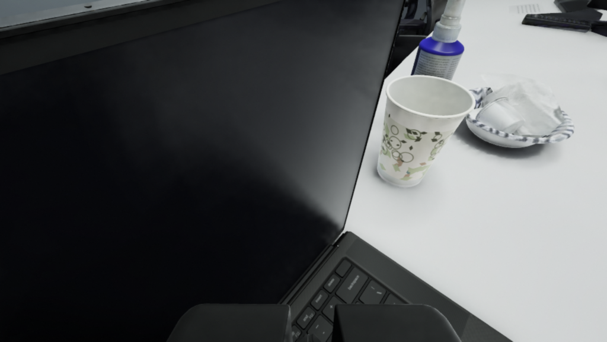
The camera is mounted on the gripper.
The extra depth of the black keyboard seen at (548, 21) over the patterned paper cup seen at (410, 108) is 43 cm.
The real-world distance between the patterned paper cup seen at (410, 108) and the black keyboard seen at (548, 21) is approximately 83 cm.
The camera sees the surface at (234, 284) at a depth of 12 cm.
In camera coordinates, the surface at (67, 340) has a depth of 6 cm.
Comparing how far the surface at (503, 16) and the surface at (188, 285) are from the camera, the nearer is the surface at (188, 285).
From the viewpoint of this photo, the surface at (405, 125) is 25 cm away.
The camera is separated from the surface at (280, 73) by 7 cm.
